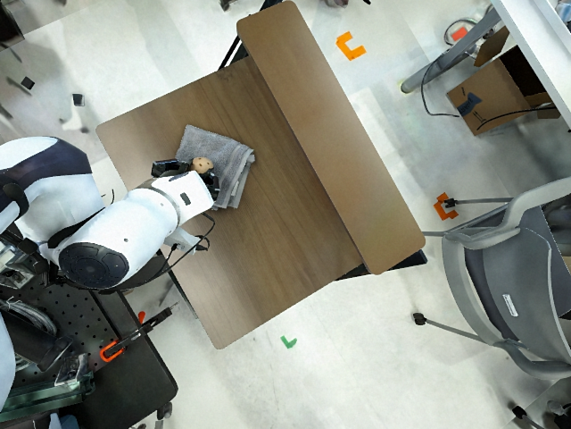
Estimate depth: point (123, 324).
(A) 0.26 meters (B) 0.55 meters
B
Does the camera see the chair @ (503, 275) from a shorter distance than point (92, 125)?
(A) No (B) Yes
B
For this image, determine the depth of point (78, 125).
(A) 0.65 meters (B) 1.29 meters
B
